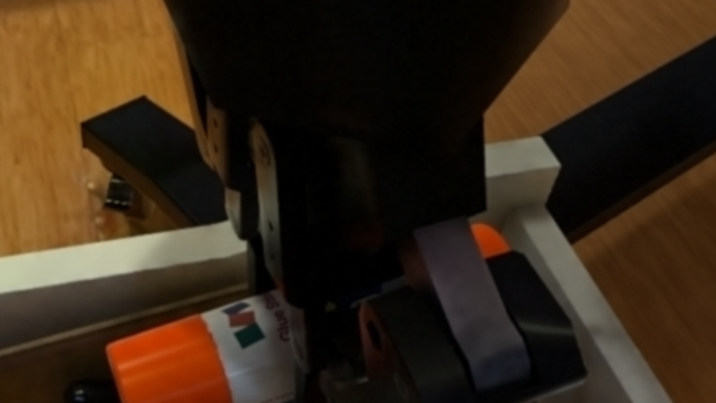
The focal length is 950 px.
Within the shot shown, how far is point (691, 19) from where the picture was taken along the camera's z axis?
1.30m

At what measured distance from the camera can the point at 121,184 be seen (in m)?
0.84

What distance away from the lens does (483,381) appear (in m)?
0.14

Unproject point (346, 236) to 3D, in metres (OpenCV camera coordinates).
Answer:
(-0.002, 0.006, 0.163)

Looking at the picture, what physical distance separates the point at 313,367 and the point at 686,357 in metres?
0.78

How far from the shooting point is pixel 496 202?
0.35 meters

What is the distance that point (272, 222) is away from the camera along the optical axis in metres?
0.17

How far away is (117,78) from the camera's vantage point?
109.0 centimetres

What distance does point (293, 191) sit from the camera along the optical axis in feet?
0.54

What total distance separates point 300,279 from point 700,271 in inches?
34.49

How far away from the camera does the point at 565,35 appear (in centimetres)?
124.7

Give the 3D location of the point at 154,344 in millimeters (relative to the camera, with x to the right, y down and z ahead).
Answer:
(-49, 34, 223)

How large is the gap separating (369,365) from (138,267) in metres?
0.18

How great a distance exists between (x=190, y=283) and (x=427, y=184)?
0.20 m

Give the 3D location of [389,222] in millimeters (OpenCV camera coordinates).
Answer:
(4, 3, 146)

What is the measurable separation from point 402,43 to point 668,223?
0.95 metres

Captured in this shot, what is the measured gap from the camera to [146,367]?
0.716ft
